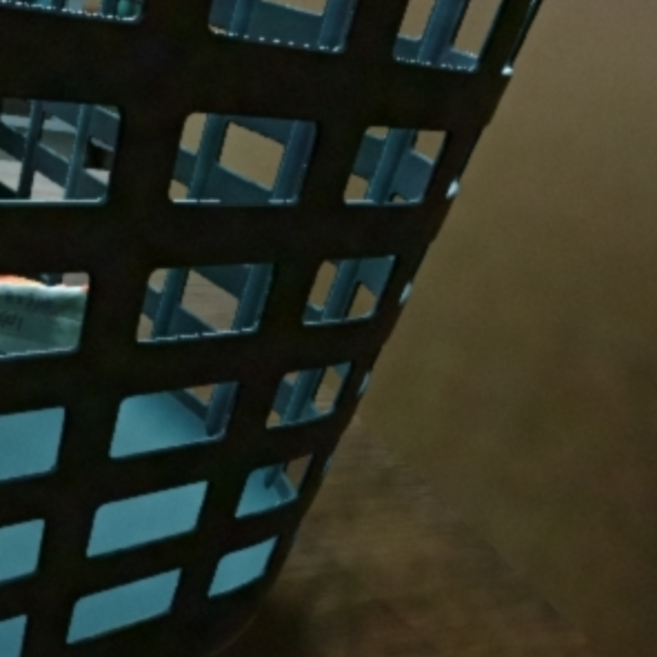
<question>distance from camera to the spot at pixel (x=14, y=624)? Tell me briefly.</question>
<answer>Its depth is about 191 mm.</answer>
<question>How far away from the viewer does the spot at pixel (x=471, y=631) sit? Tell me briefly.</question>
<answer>About 287 mm.</answer>
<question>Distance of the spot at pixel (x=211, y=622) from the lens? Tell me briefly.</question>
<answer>Roughly 193 mm from the viewpoint.</answer>
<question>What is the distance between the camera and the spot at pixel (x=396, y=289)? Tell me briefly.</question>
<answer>I'd estimate 179 mm.</answer>
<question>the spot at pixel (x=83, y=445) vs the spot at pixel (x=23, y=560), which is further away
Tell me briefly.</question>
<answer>The spot at pixel (x=23, y=560) is deeper.</answer>
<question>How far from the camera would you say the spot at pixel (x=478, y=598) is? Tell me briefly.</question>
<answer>Its depth is about 306 mm.</answer>
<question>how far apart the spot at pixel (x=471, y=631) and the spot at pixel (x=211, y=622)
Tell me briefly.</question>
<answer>About 122 mm apart.</answer>
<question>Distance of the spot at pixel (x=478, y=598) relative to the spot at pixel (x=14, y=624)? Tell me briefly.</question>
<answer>I get 170 mm.</answer>
